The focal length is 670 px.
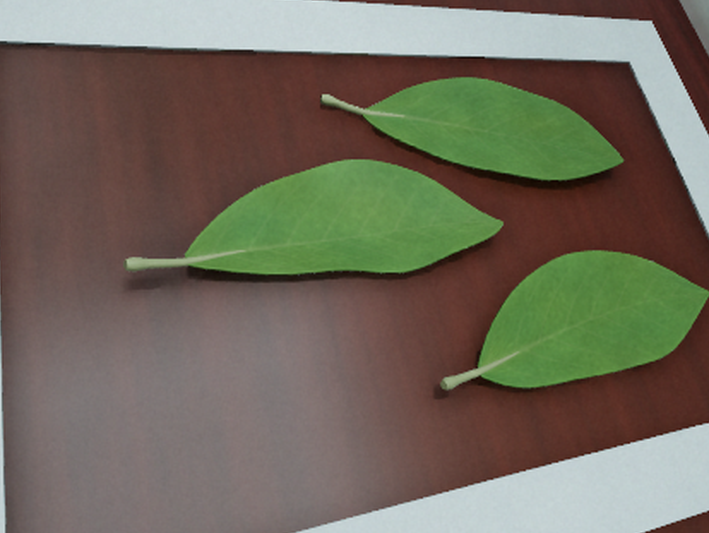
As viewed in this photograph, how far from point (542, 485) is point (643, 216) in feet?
0.377

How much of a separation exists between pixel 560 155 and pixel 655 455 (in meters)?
0.110

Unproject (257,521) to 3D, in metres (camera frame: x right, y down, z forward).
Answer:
(-0.023, 0.063, 0.168)

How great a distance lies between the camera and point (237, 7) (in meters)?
0.237

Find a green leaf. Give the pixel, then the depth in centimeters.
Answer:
(528, 124), 24.8 centimeters

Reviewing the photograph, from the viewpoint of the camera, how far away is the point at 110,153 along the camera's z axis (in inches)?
8.00

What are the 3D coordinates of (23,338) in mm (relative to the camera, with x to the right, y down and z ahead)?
(-81, 18, 175)

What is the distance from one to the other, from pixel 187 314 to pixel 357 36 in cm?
12.1

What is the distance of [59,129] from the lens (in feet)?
0.665

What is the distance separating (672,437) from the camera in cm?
20.3

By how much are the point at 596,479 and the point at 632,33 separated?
200 mm

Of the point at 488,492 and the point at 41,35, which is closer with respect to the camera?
the point at 488,492

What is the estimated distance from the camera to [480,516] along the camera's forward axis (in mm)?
179

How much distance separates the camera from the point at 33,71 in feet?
0.686

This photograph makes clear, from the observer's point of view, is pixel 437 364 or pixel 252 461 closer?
pixel 252 461

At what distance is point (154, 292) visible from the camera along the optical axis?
0.188 meters

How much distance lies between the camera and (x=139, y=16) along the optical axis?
22.5cm

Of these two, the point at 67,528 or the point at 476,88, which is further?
the point at 476,88
